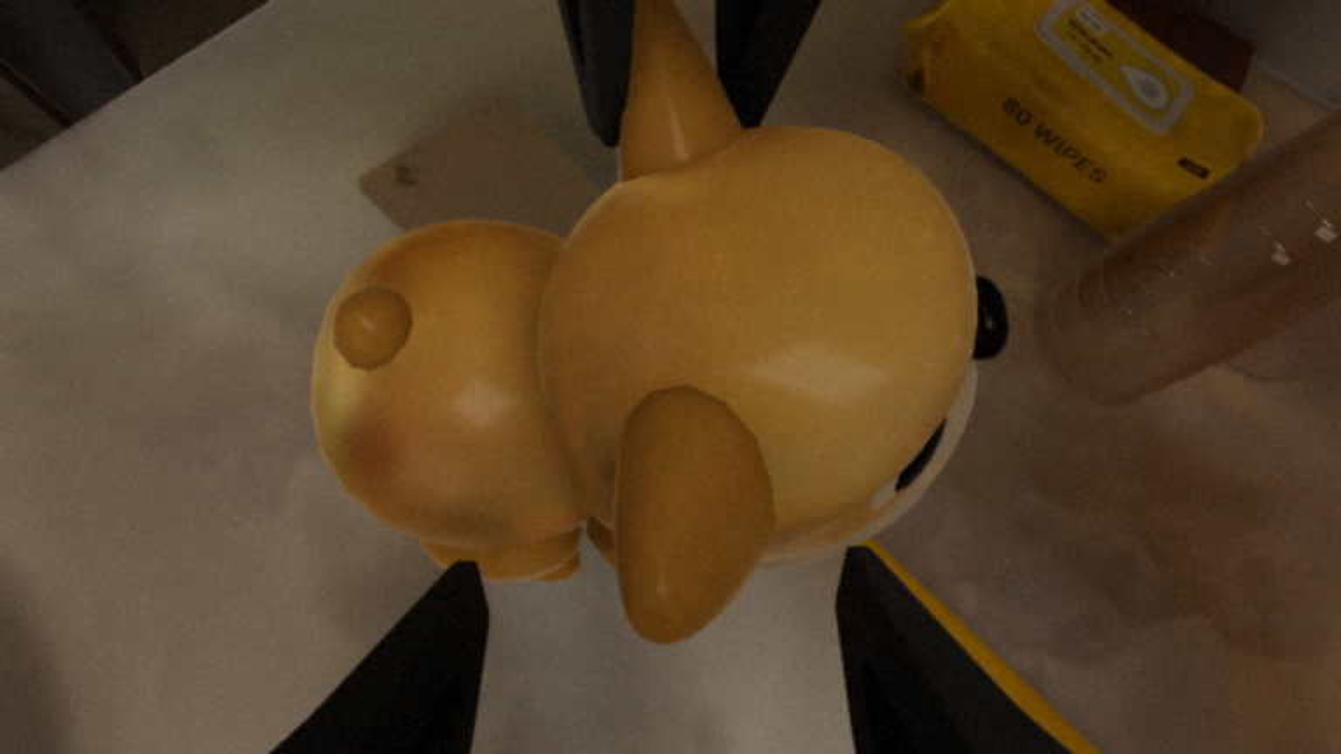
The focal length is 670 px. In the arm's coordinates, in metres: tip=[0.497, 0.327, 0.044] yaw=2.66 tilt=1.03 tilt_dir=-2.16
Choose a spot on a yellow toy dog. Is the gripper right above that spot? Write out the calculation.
Yellow toy dog: at (781, 281)
Where the gripper would land: (649, 586)
Error right in the image ≈ 0.018 m
Error up in the image ≈ 0.048 m
Image right, in the arm's axes = (cos(yaw), sin(yaw)) = (cos(2.66), sin(2.66)) = (-0.886, 0.463)
Image up, in the arm's axes = (-sin(yaw), cos(yaw)) = (-0.463, -0.886)
Move = error right × image right + error up × image up = 0.018 × (-0.886, 0.463) + 0.048 × (-0.463, -0.886) = (-0.038, -0.034) m
Target = tip + move = (0.497, 0.327) + (-0.038, -0.034) = (0.459, 0.293) m
Distance to move = √((-0.038)² + (-0.034)²) = 0.051 m
Lined up (within 0.02 m)? 0.051 ≥ 0.02, so no
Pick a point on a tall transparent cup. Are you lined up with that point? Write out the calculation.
Tall transparent cup: at (1230, 259)
Where the gripper would land: (649, 586)
Error right in the image ≈ 0.255 m
Error up in the image ≈ 0.145 m
Image right, in the arm's axes = (cos(yaw), sin(yaw)) = (cos(2.66), sin(2.66)) = (-0.886, 0.463)
Image up, in the arm's axes = (-sin(yaw), cos(yaw)) = (-0.463, -0.886)
Move = error right × image right + error up × image up = 0.255 × (-0.886, 0.463) + 0.145 × (-0.463, -0.886) = (-0.293, -0.010) m
Target = tip + move = (0.497, 0.327) + (-0.293, -0.010) = (0.204, 0.317) m
Distance to move = √((-0.293)² + (-0.010)²) = 0.293 m
Lined up (within 0.02 m)? 0.293 ≥ 0.02, so no
